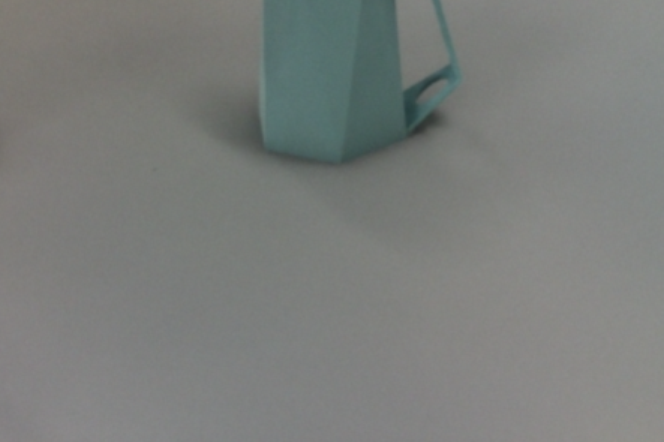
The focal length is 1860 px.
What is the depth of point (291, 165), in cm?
97.5
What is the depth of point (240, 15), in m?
1.138
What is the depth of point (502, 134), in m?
0.990
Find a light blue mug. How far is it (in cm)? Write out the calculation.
Position in the image: (303, 51)
Edge pixels: (261, 43), (452, 43)
Size in pixels = 452 - 261 = 191 px
Real size ~ 10.1 cm
Distance = focal length * real size / size in pixels = 1860 * 10.1 / 191 = 98.4 cm
